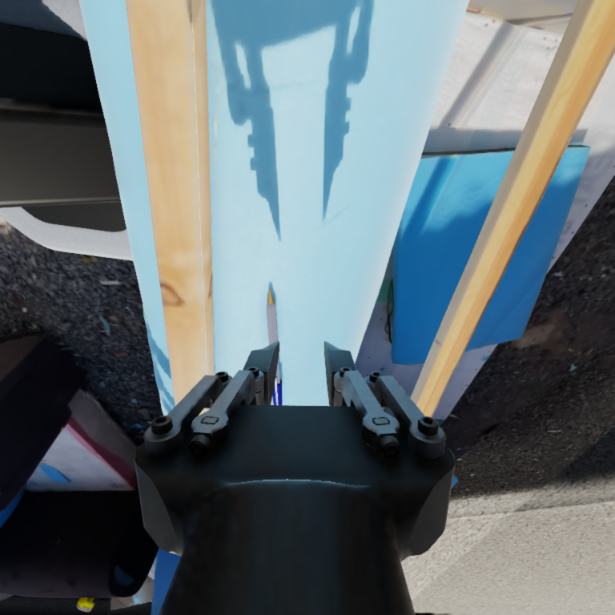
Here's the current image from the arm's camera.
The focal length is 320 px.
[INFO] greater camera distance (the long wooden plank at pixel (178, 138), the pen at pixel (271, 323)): The pen
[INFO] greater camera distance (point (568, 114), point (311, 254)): Point (568, 114)
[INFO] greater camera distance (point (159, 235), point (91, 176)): Point (91, 176)
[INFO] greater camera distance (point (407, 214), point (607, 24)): Point (407, 214)
